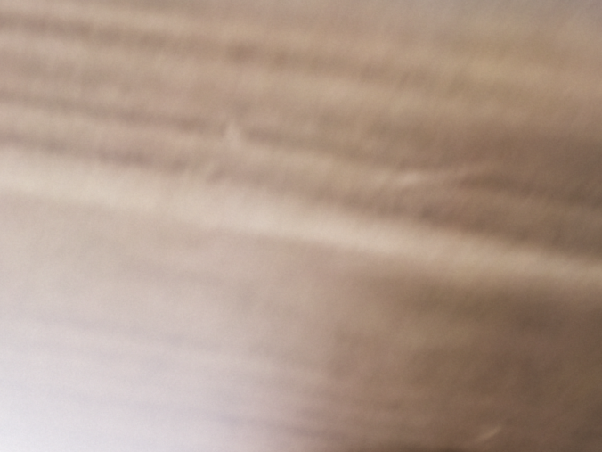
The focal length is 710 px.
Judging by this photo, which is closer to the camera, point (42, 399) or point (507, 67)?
point (42, 399)

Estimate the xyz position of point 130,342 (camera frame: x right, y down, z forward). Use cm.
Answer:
(-4.7, 3.2, 19.3)

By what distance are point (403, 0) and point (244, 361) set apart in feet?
0.375

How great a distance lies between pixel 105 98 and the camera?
0.204m

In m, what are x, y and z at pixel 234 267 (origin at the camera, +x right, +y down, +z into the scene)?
(-0.018, 0.011, 0.197)

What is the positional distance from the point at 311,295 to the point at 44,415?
0.079 meters

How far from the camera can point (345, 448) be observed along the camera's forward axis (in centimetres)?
19.0

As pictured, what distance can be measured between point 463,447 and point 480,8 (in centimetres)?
12.5

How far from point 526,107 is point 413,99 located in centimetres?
3.3

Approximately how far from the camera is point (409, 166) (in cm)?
20.4

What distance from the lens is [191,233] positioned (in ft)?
0.650

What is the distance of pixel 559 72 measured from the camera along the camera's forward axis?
0.688 feet

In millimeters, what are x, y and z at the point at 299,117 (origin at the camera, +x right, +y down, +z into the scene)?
(0, -31, 205)

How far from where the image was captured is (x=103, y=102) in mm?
204

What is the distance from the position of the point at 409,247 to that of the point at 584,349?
0.180 ft

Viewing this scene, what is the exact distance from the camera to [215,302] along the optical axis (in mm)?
195

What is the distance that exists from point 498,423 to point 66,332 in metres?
0.119

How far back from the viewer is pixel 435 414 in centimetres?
19.2

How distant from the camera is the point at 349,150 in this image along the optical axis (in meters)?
0.204
